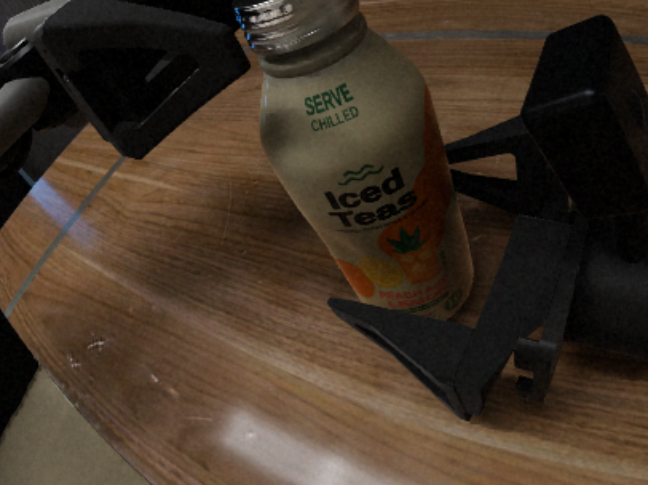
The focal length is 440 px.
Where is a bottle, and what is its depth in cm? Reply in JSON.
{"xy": [358, 133], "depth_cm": 13.5}
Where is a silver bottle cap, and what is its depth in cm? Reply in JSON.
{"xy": [283, 15], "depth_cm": 11.4}
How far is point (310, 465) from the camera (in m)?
0.197
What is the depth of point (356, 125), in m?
0.134
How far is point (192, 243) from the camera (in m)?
0.337
